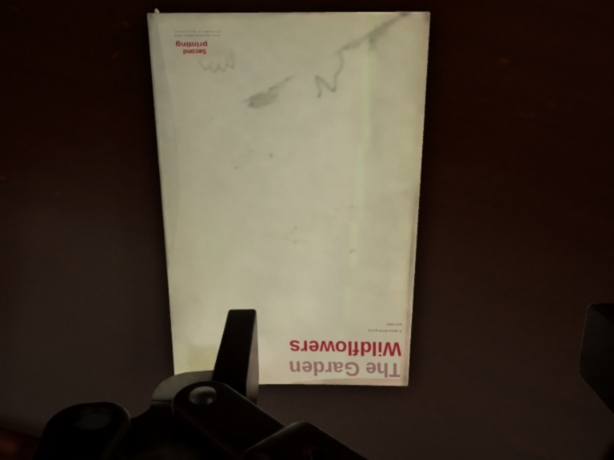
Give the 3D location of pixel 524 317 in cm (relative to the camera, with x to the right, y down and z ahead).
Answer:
(11.3, 4.5, 30.7)

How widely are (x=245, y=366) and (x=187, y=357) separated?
19.7cm

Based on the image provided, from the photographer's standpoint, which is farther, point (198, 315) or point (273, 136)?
point (198, 315)

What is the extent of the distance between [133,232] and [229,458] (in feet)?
0.738

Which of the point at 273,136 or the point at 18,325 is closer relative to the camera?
the point at 273,136

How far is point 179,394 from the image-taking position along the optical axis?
108mm

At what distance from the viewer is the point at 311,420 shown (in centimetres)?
33.3

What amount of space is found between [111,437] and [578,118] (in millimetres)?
252

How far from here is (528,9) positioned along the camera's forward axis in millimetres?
260

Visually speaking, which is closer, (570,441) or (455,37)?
(455,37)

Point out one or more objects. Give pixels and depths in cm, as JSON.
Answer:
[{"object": "white booklet", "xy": [291, 229], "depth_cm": 28.9}]

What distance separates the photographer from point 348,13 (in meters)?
0.257

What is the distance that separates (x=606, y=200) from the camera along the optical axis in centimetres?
28.6

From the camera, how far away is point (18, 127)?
0.942 ft

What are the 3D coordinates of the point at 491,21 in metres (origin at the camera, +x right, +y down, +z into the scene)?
(0.081, -0.092, 0.262)

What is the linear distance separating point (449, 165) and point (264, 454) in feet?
0.721

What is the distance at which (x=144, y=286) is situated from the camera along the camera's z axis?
31.1 cm

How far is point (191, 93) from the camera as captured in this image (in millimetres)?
271
